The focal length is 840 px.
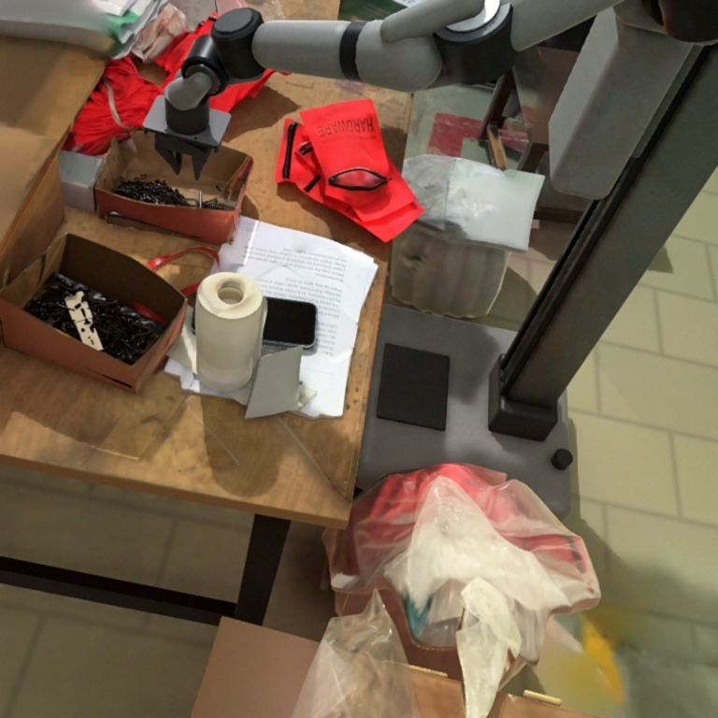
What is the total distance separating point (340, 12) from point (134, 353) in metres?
0.837

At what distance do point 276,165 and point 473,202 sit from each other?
69.2cm

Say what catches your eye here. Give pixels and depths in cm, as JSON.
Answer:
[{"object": "red pouch", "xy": [363, 161], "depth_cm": 129.8}, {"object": "brown box", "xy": [263, 669], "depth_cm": 121.7}]

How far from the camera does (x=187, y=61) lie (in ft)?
3.293

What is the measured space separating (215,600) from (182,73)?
0.893m

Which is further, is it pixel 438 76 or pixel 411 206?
pixel 411 206

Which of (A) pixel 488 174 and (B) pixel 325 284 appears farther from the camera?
(A) pixel 488 174

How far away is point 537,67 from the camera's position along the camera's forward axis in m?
2.433

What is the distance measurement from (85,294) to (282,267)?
0.285 m

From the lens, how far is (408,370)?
1845 mm

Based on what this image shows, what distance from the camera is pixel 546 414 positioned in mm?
1746

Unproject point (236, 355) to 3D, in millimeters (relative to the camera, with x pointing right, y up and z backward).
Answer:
(-150, 4, -1032)

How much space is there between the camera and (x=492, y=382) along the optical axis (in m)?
1.838

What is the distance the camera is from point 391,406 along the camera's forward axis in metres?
1.781

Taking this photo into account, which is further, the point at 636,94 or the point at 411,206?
the point at 411,206

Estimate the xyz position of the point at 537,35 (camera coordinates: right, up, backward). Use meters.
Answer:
(0.182, 0.329, -0.861)

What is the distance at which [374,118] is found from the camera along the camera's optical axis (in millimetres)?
1351

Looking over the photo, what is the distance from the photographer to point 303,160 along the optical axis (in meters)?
1.347
